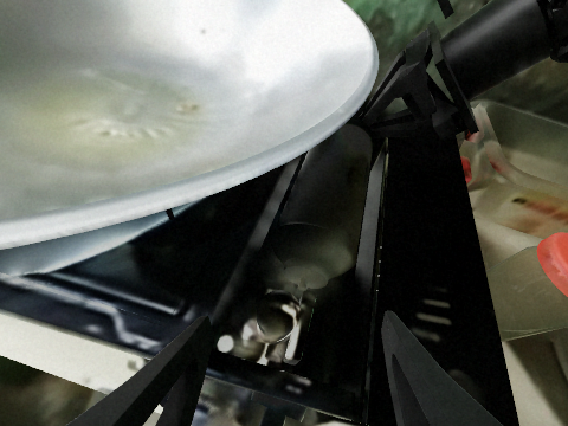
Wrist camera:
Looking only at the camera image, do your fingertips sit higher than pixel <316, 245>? No
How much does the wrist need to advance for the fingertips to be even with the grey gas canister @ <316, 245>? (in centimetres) 6.1 centimetres
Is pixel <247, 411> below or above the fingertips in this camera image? Below
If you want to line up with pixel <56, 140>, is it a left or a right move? Left
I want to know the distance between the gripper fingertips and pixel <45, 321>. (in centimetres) 12.4 centimetres
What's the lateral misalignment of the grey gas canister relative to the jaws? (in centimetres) 0.8 centimetres right
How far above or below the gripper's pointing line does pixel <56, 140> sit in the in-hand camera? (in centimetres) 5.5 centimetres up
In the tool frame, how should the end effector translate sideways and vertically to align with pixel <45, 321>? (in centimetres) 12.3 centimetres left, then 1.2 centimetres down
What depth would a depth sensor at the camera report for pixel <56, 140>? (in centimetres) 15.8 centimetres
